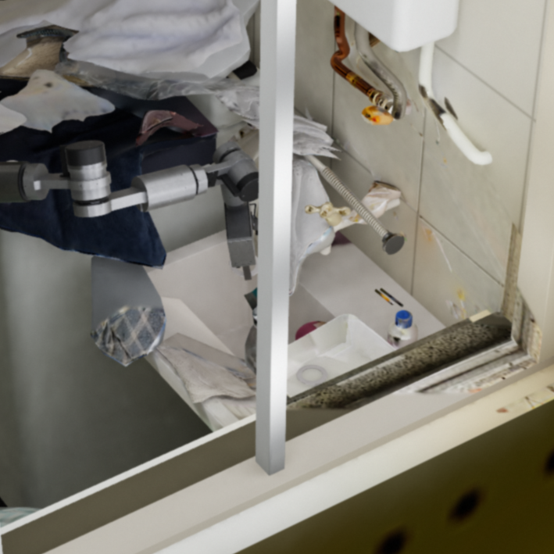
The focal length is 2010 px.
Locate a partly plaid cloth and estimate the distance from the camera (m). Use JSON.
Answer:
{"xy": [122, 306], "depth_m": 3.779}

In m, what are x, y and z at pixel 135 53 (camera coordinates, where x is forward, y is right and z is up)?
(3.965, -0.279, 0.441)

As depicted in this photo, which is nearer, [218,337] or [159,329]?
[159,329]

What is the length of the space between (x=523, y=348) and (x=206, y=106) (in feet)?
2.866

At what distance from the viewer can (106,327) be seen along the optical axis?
379.3 cm

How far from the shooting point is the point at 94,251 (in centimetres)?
375.4

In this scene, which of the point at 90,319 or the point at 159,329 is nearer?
the point at 159,329

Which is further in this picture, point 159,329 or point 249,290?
point 249,290

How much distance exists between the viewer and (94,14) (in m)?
4.052

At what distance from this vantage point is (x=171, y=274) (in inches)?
155.62

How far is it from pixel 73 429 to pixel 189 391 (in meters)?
0.672

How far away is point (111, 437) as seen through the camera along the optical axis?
4.332 meters

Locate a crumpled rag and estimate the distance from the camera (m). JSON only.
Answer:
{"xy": [205, 369], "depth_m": 3.719}

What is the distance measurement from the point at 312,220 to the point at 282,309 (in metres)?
0.688

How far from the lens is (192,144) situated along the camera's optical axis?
13.058ft

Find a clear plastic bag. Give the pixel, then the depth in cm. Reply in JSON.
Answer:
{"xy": [170, 83], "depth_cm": 387.6}

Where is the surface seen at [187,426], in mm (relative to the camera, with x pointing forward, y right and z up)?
(4461, -198, -331)

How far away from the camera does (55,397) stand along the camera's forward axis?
416.2 centimetres

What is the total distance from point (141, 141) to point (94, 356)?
1.903 feet

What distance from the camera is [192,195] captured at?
3296 millimetres
